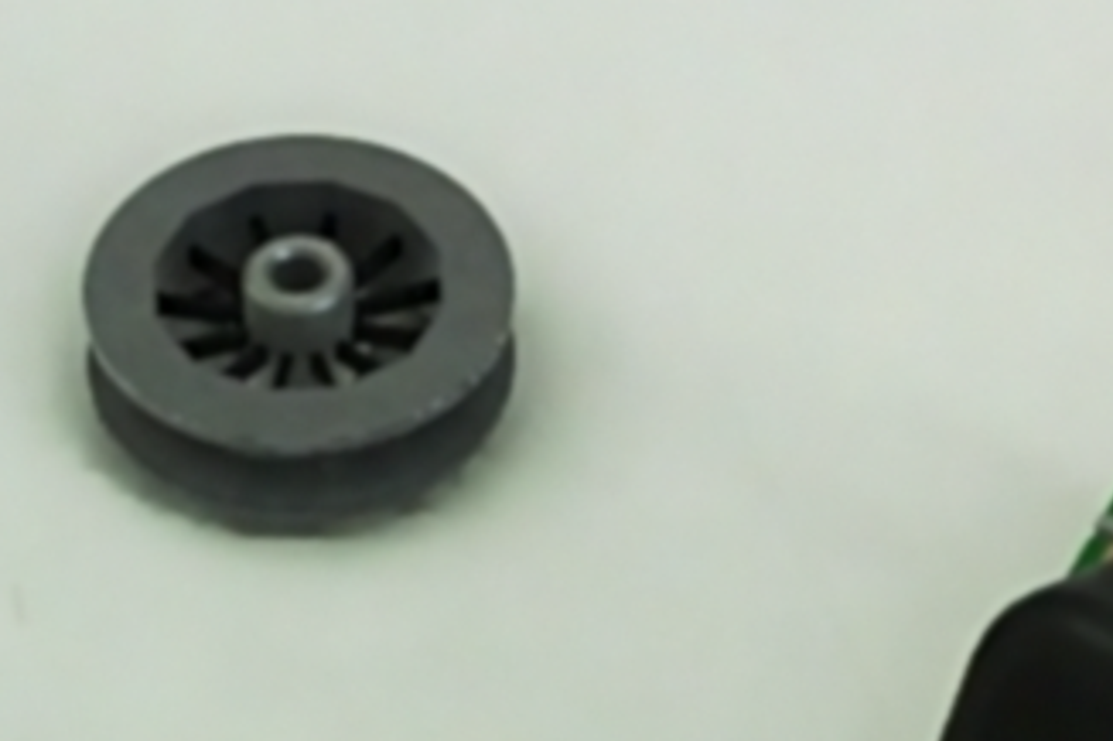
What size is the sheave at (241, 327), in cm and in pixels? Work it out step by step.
Physical size ~ 6.6 cm
Edges: (86, 327), (511, 327)
Apparent size = 511 - 86 = 425 px
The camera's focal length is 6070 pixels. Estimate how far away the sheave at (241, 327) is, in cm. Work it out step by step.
Depth = focal length * physical size / apparent size = 6070 * 6.6 / 425 = 94.3 cm
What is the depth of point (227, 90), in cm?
101.4
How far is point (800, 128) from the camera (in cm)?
100.0
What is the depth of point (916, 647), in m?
0.919
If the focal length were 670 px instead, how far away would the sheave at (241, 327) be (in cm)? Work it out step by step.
Depth = focal length * physical size / apparent size = 670 * 6.6 / 425 = 10.4 cm
